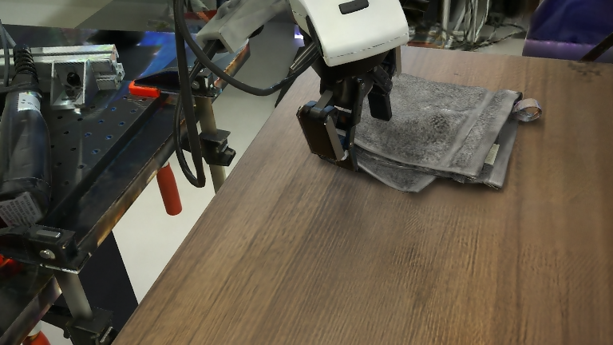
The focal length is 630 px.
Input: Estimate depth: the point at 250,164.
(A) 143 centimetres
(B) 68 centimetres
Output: B
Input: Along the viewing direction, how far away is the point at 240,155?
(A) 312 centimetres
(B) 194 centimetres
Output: B
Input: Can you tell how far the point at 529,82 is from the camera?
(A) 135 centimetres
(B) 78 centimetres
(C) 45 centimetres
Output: B
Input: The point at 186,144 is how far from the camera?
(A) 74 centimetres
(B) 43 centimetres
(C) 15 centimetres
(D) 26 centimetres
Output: A
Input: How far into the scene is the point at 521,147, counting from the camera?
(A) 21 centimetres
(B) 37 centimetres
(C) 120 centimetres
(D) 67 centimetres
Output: D
